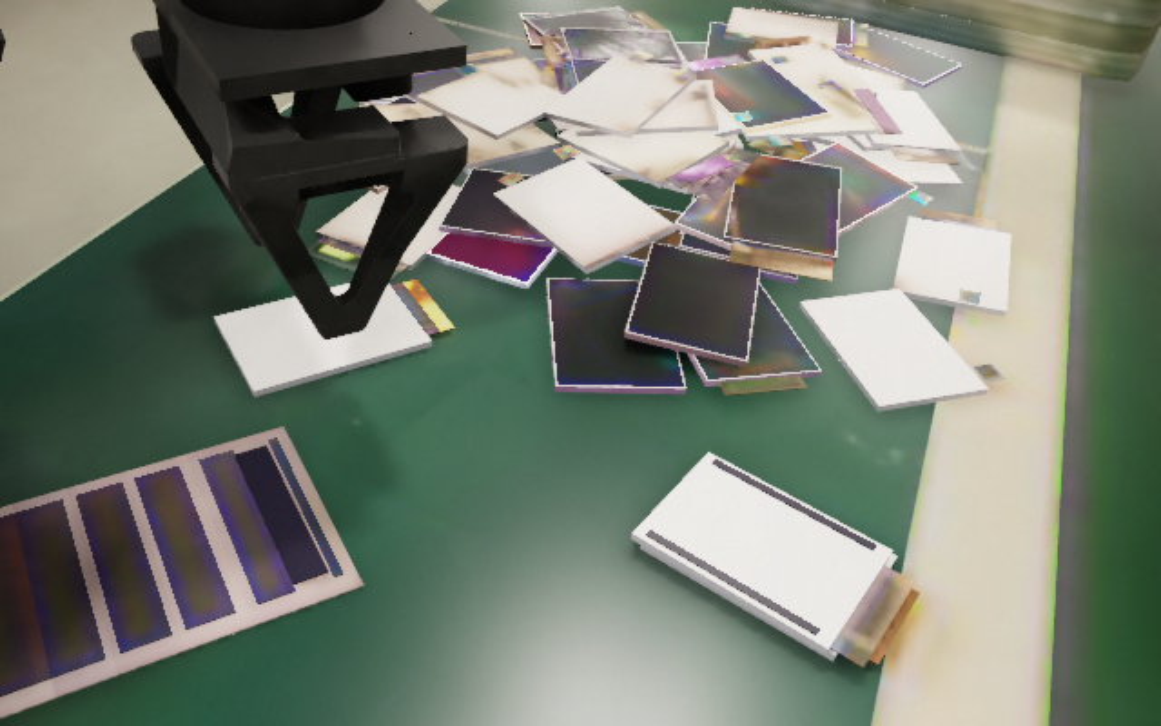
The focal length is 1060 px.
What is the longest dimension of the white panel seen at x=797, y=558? 2.9 inches.
